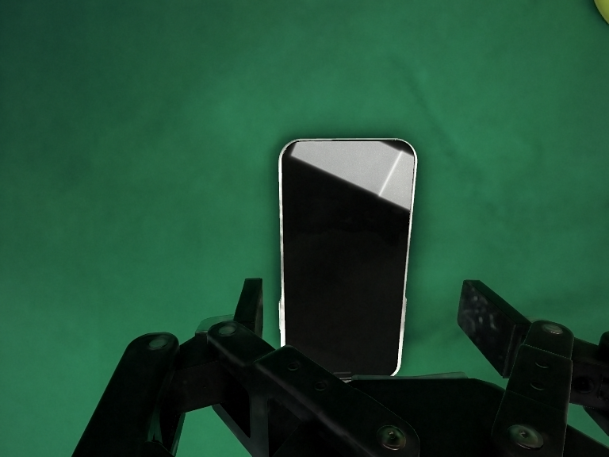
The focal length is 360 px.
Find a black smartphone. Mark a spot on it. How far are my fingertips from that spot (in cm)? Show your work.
Where the fingertips would meet: at (355, 286), depth: about 16.9 cm
Black smartphone: at (354, 213), depth: about 19.6 cm
Ahead = object depth - fingertip depth = 19.6 - 16.9 = 2.7 cm
Right of the fingertips: about 0.3 cm
Down from the fingertips: about -3.5 cm
Distance = sqrt(ahead^2 + right^2 + down^2) = sqrt(2.7^2 + 0.3^2 + (-3.5)^2) = 4.4 cm
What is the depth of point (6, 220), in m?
0.197
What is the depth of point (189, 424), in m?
0.241
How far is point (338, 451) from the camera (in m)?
0.070
